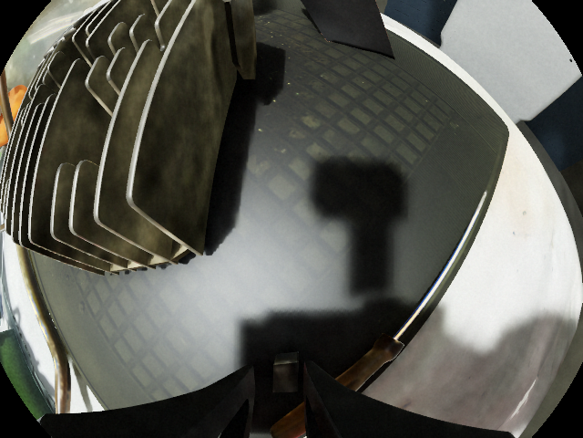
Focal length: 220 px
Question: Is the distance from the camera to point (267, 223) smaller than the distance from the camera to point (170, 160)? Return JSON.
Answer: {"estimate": false}

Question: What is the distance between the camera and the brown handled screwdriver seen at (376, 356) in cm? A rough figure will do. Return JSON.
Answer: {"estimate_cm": 9}

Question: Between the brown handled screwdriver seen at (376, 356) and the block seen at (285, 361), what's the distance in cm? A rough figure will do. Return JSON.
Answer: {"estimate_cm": 4}

